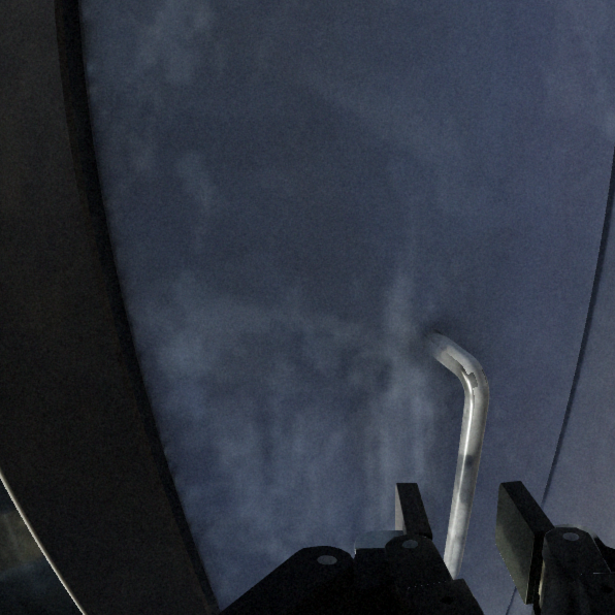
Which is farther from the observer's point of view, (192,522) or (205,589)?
(205,589)

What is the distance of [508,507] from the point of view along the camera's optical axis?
14.2 centimetres

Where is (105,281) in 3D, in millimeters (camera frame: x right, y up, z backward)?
(-51, 8, -132)

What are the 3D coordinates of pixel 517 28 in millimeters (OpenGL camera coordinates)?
(57, 82, -135)

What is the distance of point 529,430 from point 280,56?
0.18m

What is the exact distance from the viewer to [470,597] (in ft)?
0.27

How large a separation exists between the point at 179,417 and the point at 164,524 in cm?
2.9

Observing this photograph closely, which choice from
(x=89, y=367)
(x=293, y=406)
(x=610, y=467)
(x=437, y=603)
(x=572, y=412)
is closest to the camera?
(x=437, y=603)

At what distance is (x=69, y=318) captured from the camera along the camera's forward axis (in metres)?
0.10

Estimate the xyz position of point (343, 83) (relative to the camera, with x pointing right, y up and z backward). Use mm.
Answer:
(7, 54, -123)

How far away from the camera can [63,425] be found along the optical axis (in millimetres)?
113

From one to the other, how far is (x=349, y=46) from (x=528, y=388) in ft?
0.48

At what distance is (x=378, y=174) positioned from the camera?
0.14 metres

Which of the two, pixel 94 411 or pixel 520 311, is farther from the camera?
pixel 520 311

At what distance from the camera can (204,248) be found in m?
0.13

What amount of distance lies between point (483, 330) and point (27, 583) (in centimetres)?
48.8

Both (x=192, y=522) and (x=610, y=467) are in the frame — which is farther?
(x=610, y=467)

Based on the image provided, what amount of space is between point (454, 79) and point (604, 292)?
0.12 metres

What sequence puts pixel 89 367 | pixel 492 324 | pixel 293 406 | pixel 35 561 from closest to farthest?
pixel 89 367 → pixel 293 406 → pixel 492 324 → pixel 35 561

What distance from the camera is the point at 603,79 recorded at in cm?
15.5

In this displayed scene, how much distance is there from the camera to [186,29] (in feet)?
0.34

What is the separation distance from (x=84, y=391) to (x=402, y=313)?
9.1 cm

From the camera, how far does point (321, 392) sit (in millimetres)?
157
